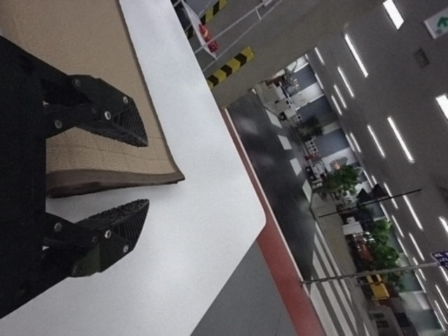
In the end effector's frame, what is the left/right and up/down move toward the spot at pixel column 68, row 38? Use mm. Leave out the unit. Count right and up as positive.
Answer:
[-109, +159]
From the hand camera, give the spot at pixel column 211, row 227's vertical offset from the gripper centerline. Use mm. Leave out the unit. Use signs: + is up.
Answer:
-93
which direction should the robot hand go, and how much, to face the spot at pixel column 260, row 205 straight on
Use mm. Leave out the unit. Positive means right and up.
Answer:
[+149, -93]
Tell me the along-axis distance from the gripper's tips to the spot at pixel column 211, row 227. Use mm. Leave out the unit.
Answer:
145
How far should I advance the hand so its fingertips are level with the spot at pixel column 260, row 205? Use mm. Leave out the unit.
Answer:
370
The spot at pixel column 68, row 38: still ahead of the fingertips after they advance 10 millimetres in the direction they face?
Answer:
yes
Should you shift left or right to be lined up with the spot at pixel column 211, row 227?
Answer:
right
